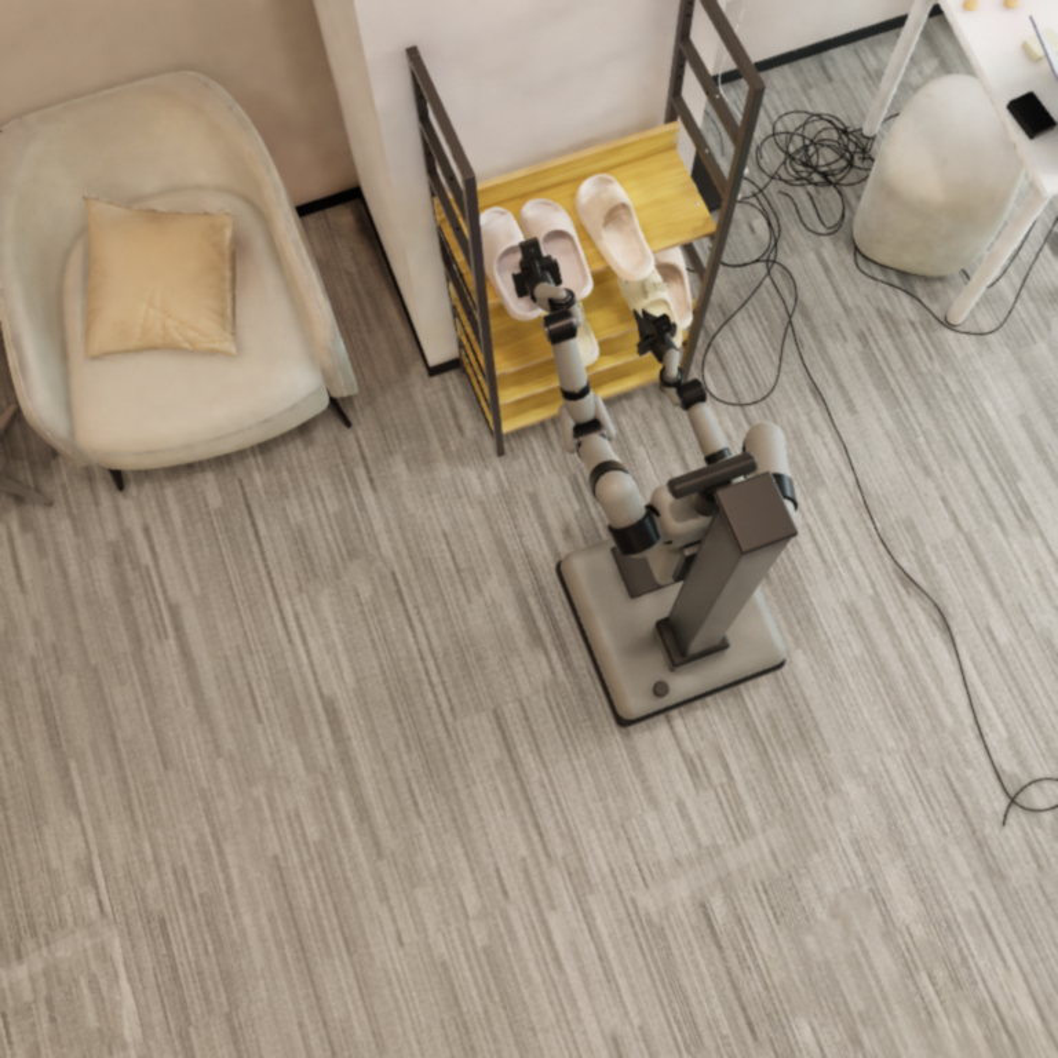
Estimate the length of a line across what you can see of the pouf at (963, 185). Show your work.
Physical size ≈ 39.6 cm
Endpoints: (877, 151), (1010, 205)
Apparent size = sqrt((1010 - 877)^2 + (205 - 151)^2) = 144 px
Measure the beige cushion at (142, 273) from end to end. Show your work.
Physical size ≈ 35.9 cm
Endpoints: (89, 274), (235, 273)
Apparent size = sqrt((235 - 89)^2 + (274 - 273)^2) = 146 px
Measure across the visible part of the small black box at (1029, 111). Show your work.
Physical size ≈ 11.3 cm
Endpoints: (1018, 97), (1045, 133)
Apparent size = sqrt((1045 - 1018)^2 + (133 - 97)^2) = 45 px
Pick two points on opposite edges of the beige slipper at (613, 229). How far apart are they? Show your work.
Physical size ≈ 10.8 cm
Endpoints: (593, 241), (636, 217)
Apparent size = sqrt((636 - 593)^2 + (241 - 217)^2) = 49 px
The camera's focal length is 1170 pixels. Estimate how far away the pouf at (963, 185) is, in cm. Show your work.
Depth = focal length * physical size / apparent size = 1170 * 39.6 / 144 = 321.8 cm
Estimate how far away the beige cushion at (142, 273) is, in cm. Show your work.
Depth = focal length * physical size / apparent size = 1170 * 35.9 / 146 = 287.7 cm
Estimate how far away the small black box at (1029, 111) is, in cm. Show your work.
Depth = focal length * physical size / apparent size = 1170 * 11.3 / 45 = 293.8 cm
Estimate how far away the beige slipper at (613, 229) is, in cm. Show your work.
Depth = focal length * physical size / apparent size = 1170 * 10.8 / 49 = 257.9 cm
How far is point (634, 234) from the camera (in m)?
2.644
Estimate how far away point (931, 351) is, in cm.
351.6
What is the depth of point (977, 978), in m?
2.986
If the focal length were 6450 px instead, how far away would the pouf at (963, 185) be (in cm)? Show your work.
Depth = focal length * physical size / apparent size = 6450 * 39.6 / 144 = 1773.8 cm
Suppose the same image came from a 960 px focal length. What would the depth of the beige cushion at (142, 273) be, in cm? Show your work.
Depth = focal length * physical size / apparent size = 960 * 35.9 / 146 = 236.1 cm
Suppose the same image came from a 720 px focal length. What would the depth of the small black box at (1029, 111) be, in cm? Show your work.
Depth = focal length * physical size / apparent size = 720 * 11.3 / 45 = 180.8 cm
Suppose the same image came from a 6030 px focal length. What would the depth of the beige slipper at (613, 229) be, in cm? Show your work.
Depth = focal length * physical size / apparent size = 6030 * 10.8 / 49 = 1329.1 cm
